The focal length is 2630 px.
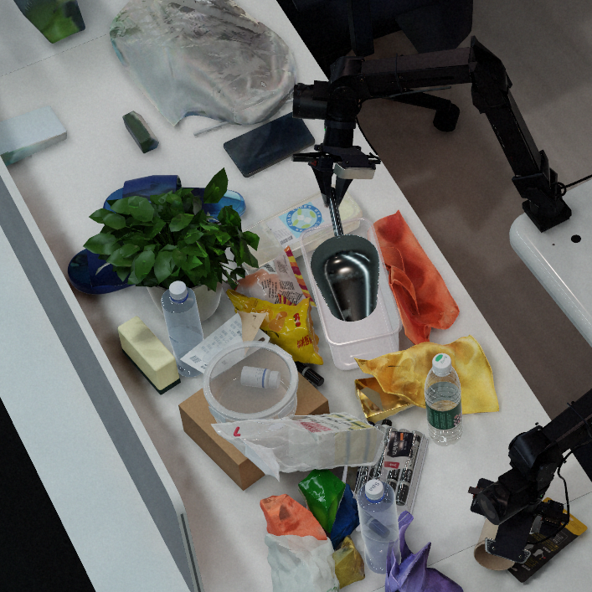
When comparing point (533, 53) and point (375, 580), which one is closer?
point (375, 580)

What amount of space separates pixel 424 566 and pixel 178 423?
0.539 metres

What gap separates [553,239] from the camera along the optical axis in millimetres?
4841

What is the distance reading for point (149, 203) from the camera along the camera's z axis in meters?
4.678

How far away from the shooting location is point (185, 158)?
5026 mm

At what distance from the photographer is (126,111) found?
5111mm

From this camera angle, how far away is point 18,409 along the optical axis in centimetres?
470.7

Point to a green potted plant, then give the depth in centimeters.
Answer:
[178,246], 463.5 centimeters

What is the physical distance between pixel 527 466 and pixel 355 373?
637 millimetres

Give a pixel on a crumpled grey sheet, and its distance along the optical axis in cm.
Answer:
(175, 30), 516.9 cm

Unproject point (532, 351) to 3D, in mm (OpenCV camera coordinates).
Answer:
(503, 118, 5595)

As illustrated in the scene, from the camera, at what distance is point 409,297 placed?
472.5 cm

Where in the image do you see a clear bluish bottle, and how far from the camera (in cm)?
(372,532), 432.5 cm

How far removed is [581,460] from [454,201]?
0.832 metres

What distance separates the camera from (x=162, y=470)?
4196mm

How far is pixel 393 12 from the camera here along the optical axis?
219.10 inches

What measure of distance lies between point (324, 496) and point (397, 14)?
1493 millimetres

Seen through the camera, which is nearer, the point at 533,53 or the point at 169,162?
the point at 169,162

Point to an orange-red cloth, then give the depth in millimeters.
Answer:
(434, 301), 4740 millimeters

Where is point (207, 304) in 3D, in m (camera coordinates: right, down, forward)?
(-0.160, 0.015, 4.735)

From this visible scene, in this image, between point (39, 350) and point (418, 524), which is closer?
point (418, 524)
